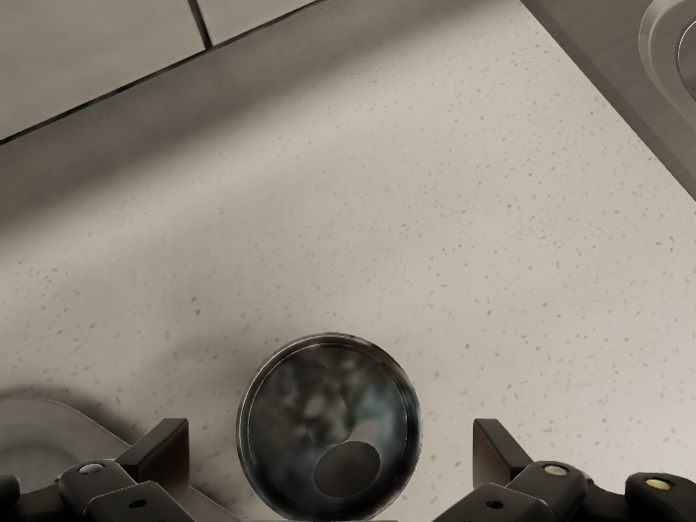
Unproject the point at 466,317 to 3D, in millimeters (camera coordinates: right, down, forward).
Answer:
(61, 29, 263)

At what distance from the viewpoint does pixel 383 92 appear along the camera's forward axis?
0.308 m

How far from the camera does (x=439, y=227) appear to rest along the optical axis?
0.279 metres

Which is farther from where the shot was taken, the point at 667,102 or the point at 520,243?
the point at 667,102

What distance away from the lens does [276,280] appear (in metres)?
0.270

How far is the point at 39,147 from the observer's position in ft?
0.970

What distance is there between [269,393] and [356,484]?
0.036 meters

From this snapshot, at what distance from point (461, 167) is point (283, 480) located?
0.204 metres

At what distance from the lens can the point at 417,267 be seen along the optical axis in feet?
0.892

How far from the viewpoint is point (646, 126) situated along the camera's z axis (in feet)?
0.970

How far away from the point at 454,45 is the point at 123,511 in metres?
0.312

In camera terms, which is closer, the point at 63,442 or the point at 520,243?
the point at 63,442

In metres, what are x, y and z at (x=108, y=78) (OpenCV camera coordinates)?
(-0.138, -0.105, 0.293)

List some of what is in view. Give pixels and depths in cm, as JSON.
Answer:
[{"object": "can", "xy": [300, 411], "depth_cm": 15.0}]

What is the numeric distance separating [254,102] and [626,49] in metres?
0.230

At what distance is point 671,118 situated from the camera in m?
0.296

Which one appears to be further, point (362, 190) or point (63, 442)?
point (362, 190)

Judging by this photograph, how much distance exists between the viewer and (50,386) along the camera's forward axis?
252 millimetres
